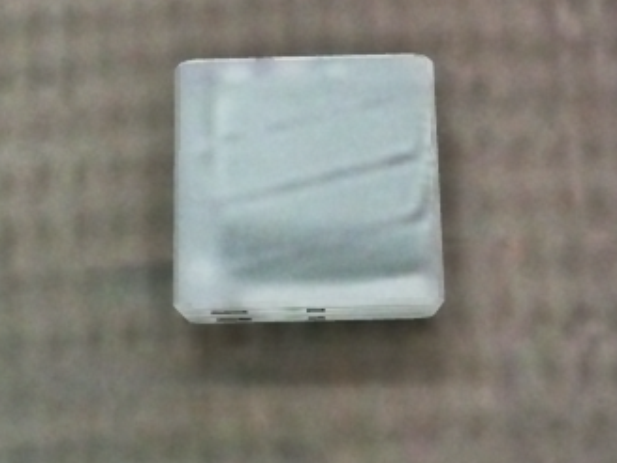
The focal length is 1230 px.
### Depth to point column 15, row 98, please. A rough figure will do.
Its depth is about 27 cm.

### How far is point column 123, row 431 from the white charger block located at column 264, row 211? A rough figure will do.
It's about 6 cm.

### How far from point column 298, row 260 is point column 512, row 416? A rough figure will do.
roughly 6 cm

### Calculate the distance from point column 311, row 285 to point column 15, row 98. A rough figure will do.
approx 8 cm

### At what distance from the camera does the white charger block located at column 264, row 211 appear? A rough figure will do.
It's about 24 cm away.

